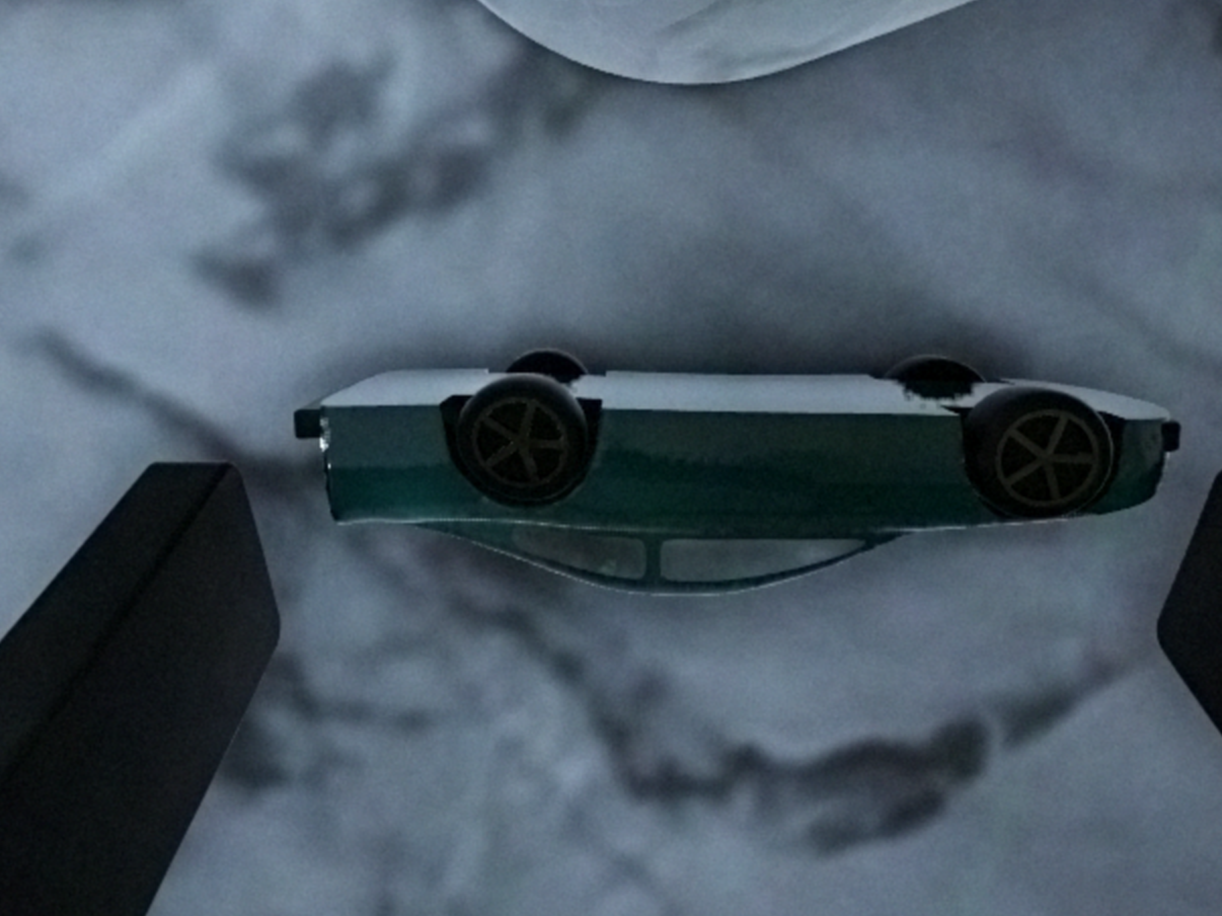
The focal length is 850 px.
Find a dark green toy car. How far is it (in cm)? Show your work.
Location: (392, 448)
Endpoints: (322, 467), (1160, 481)
Apparent size = √((1160 - 322)² + (481 - 467)²) = 838 px
Actual size ≈ 6.6 cm
Distance = focal length · actual size / apparent size = 850 · 6.6 / 838 = 6.7 cm
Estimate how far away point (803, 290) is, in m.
0.09
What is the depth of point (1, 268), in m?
0.09
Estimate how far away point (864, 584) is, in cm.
9.5
